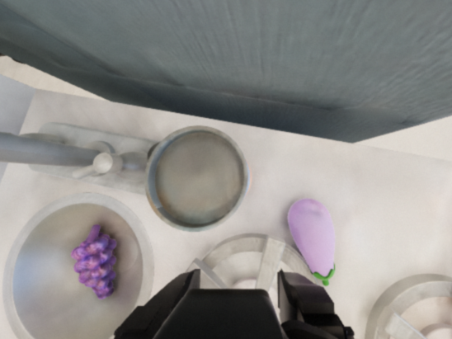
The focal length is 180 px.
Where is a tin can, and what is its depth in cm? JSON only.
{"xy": [219, 176], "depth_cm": 11.8}
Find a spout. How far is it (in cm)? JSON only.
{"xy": [17, 149], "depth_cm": 11.8}
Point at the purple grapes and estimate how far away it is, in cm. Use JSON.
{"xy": [96, 272], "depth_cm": 20.7}
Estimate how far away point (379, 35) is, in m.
0.116
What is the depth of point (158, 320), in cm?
7.2
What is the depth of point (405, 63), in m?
0.136
